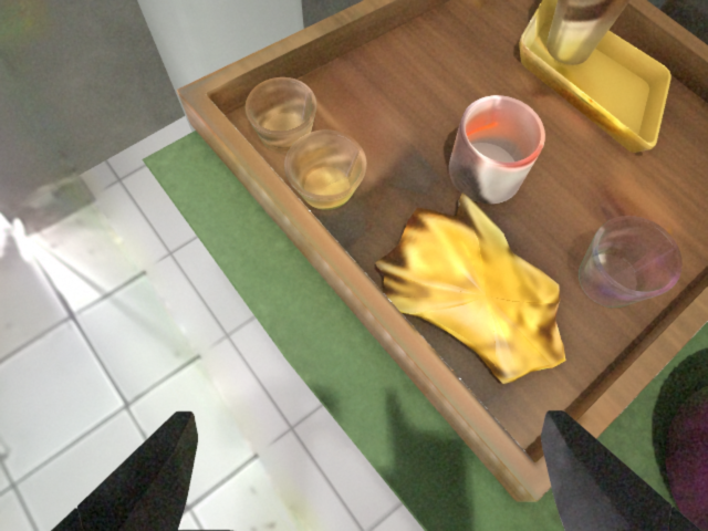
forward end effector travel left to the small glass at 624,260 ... 289 mm.
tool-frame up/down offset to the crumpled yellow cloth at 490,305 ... 123 mm down.
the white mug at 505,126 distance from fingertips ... 378 mm.
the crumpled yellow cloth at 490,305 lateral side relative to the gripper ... Right.
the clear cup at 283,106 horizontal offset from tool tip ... 66 mm left.
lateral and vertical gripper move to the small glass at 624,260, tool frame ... 211 mm right and 111 mm down.
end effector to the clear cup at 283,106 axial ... 395 mm.
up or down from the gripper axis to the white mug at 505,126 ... Down.
